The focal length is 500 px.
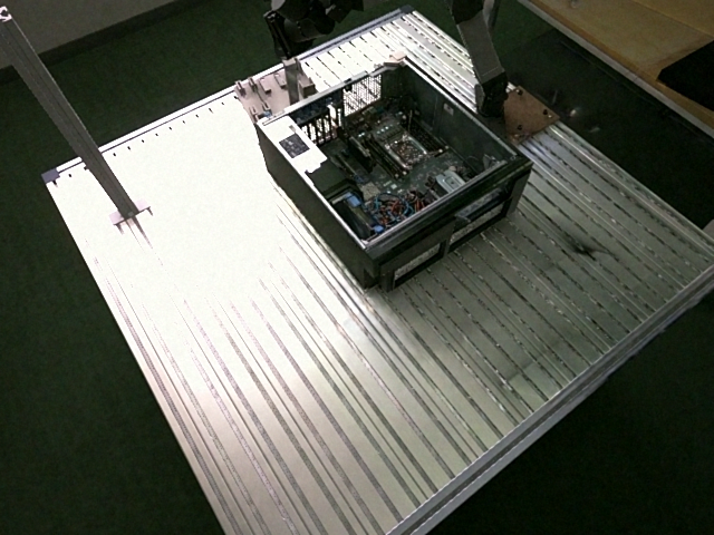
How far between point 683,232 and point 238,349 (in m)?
1.044

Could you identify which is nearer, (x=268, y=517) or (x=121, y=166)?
(x=268, y=517)

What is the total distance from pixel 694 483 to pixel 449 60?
157.9 cm

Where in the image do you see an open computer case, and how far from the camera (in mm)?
[455, 153], 1263 mm

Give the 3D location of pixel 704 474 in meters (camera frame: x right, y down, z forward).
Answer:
(1.157, 0.689, 1.671)

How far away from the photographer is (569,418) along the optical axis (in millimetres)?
1770

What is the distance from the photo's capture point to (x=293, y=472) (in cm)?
91.9

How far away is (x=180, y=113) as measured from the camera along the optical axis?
1.392 m

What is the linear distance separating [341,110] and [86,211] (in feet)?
2.211

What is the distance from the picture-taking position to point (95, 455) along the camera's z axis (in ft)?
5.703

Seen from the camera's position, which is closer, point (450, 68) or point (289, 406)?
point (289, 406)

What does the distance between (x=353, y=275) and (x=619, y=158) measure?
1.849 meters

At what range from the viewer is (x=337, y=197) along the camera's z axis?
1.042 metres

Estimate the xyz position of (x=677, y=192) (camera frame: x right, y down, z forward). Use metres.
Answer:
(1.443, -0.339, 2.259)

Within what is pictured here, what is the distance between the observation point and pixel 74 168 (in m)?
1.297

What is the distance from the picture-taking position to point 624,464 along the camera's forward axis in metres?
1.691

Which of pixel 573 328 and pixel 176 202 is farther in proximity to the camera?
pixel 176 202

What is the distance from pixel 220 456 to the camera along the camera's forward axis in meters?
0.935
